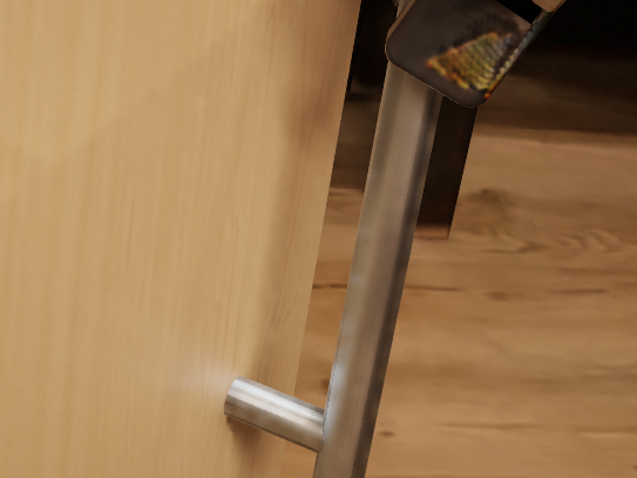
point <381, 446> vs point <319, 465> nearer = point <319, 465>
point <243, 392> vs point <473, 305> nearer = point <243, 392>
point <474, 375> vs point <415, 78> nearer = point <415, 78>
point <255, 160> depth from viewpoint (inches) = 13.7
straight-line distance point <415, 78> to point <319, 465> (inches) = 4.0
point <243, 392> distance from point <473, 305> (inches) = 36.3
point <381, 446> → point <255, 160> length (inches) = 31.7
